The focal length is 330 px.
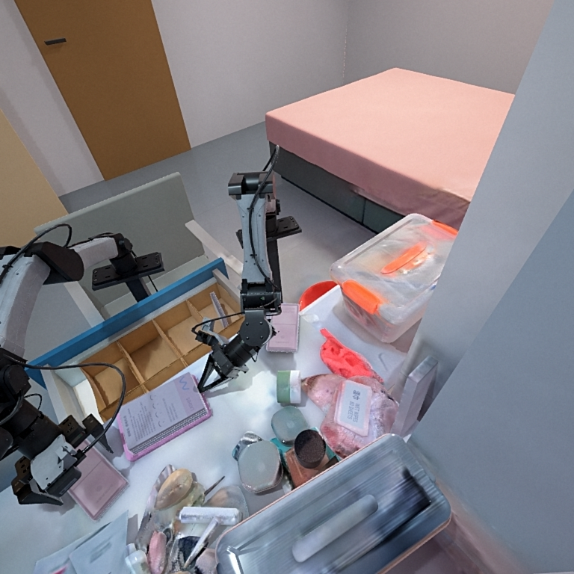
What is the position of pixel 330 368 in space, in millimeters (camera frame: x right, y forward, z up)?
(99, 742, -186)

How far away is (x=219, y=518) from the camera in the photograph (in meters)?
0.54

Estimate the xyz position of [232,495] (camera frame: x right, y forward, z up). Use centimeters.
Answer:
(-9.8, 58.2, -37.2)

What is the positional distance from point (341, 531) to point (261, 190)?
0.57m

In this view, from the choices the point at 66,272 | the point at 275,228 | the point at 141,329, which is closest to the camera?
the point at 66,272

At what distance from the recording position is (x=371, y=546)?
1.278 feet

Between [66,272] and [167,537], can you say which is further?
[66,272]

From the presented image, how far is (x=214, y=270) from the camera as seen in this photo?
1057mm

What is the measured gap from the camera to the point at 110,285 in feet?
3.21

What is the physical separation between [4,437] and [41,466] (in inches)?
2.75

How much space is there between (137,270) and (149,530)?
67.1 cm

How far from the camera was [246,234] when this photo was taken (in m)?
0.67

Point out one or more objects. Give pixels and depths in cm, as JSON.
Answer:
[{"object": "false eyelash pack", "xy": [167, 416], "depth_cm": 64.7}, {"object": "white bottle", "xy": [139, 566], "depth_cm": 50.0}, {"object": "drawer", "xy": [101, 340], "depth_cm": 92.1}]

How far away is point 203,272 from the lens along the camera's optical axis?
1.03 meters

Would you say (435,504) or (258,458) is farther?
(258,458)

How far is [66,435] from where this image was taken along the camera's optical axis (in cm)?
55.0

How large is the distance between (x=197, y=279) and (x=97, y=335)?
0.32 meters

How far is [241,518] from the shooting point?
0.56 metres
